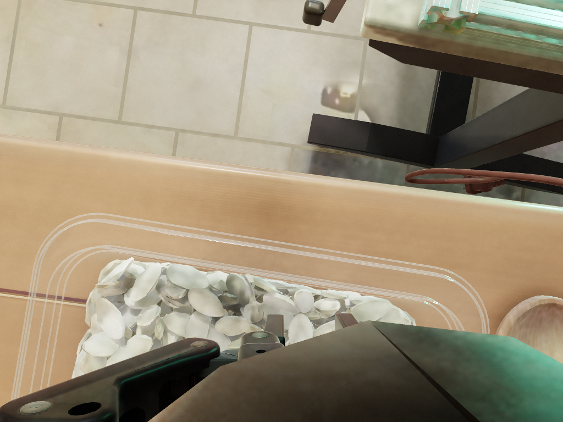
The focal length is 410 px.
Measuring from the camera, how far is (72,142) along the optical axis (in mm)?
1102

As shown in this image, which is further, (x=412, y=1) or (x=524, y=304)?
(x=412, y=1)

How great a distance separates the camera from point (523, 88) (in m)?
1.11

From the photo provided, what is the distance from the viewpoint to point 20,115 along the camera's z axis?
3.619ft

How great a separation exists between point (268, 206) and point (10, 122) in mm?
1153

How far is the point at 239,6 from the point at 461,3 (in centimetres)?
91.2

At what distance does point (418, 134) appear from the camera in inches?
37.58

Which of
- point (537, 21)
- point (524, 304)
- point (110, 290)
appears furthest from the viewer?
point (537, 21)

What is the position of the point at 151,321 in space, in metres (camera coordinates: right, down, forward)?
(-0.055, 0.047, 0.175)

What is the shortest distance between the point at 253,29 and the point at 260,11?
0.173 feet

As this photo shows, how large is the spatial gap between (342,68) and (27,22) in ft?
2.79

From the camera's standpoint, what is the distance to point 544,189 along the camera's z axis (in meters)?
0.96

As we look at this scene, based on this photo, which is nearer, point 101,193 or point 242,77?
point 101,193

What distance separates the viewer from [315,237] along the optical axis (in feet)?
0.74

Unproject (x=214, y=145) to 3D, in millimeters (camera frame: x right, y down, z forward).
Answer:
(-178, -173, 1103)

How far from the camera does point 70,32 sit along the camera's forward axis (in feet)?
3.64

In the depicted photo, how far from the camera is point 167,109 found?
1105 millimetres
